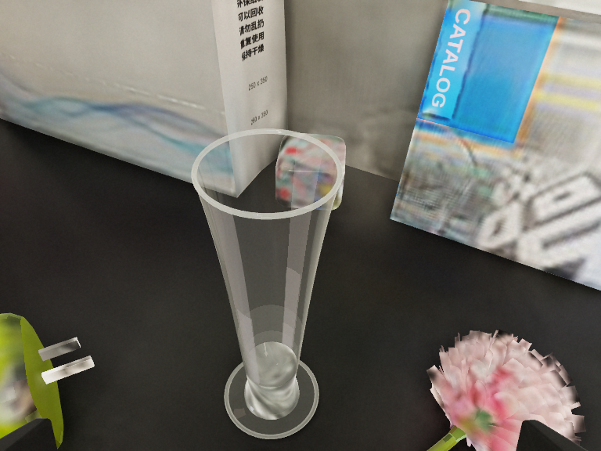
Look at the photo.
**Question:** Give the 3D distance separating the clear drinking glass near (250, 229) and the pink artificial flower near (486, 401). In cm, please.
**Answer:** 13.8 centimetres or so.

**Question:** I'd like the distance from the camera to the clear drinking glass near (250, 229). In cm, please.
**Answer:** 14.4 centimetres, roughly.

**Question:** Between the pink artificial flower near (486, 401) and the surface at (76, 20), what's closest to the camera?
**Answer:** The pink artificial flower near (486, 401) is in front.

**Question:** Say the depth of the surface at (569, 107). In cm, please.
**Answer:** It's 28.3 centimetres away.

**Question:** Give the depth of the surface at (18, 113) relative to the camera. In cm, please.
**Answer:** The surface at (18, 113) sits about 41.9 centimetres away.

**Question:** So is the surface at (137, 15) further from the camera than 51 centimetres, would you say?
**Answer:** no

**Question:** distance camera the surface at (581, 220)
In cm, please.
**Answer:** Looks like 29.9 centimetres.

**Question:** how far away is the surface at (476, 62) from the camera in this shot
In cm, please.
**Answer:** The surface at (476, 62) sits about 29.6 centimetres away.

